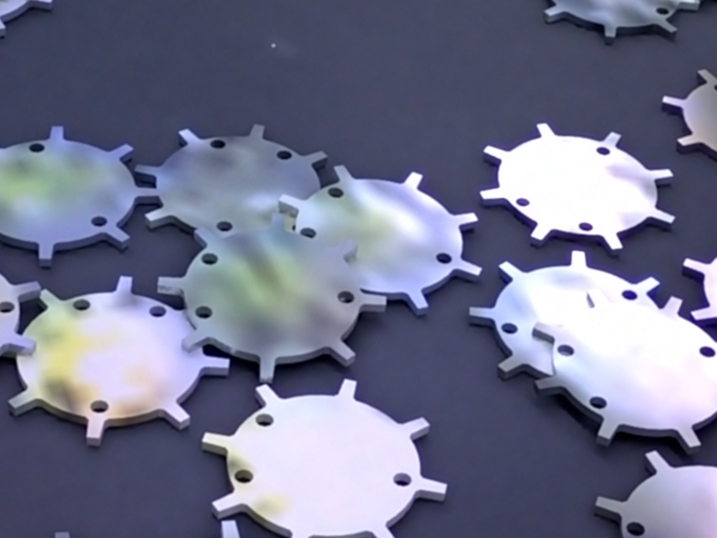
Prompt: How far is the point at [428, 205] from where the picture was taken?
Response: 385 millimeters

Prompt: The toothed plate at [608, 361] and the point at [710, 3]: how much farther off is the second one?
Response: 114 millimeters

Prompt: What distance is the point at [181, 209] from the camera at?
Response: 379 millimeters

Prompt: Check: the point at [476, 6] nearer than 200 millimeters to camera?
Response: no

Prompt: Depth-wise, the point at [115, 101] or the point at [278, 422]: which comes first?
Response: the point at [278, 422]

